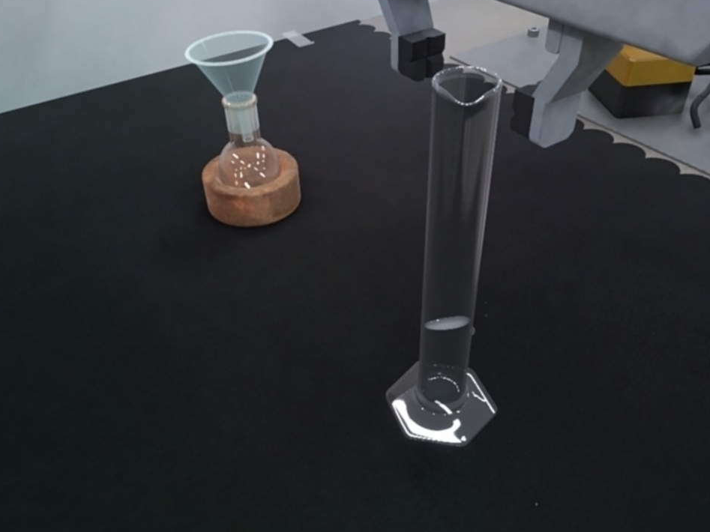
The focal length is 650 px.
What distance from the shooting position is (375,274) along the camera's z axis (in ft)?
1.537

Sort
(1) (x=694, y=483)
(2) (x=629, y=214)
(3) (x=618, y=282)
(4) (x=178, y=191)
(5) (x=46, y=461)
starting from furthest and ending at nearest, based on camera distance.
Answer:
1. (4) (x=178, y=191)
2. (2) (x=629, y=214)
3. (3) (x=618, y=282)
4. (5) (x=46, y=461)
5. (1) (x=694, y=483)

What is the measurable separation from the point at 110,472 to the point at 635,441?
285 mm

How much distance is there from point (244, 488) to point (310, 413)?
0.058m

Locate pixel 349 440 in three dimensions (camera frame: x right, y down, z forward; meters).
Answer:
(-0.003, 0.097, 0.358)

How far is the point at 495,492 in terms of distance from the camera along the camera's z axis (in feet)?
1.083

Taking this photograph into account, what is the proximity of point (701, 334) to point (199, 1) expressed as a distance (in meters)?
0.651

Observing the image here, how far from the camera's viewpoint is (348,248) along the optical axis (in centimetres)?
49.4

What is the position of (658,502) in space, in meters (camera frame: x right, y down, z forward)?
(0.152, 0.118, 0.323)

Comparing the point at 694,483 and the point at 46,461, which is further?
the point at 46,461

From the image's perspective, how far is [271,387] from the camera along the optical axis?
0.389 m

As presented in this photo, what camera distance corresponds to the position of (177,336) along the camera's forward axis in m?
0.425

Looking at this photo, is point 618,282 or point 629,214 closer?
point 618,282

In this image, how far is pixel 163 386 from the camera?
392mm

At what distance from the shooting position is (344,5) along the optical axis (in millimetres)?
888

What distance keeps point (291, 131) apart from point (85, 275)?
259mm

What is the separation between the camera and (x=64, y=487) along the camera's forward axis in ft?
1.114
